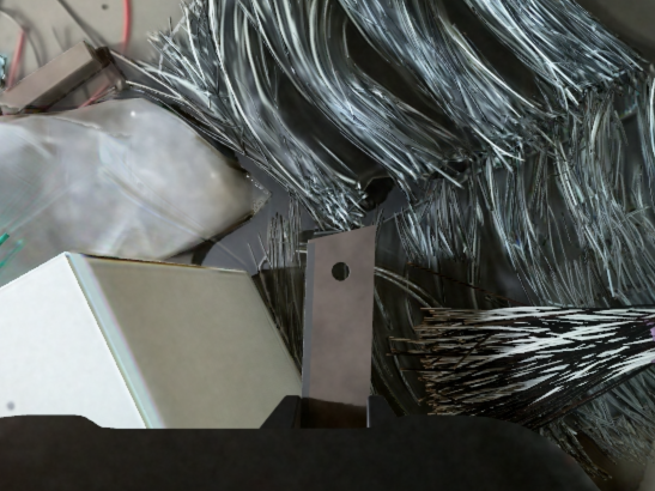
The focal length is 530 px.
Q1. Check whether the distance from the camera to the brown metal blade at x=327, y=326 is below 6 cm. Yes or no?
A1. no

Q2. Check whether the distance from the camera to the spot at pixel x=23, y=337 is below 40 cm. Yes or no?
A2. yes

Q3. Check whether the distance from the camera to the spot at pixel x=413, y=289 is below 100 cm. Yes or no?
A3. yes

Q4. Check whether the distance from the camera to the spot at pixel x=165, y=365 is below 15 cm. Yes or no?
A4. no

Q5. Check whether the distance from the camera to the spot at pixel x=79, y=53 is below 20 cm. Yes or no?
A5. no

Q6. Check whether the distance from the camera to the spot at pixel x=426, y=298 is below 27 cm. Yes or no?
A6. no

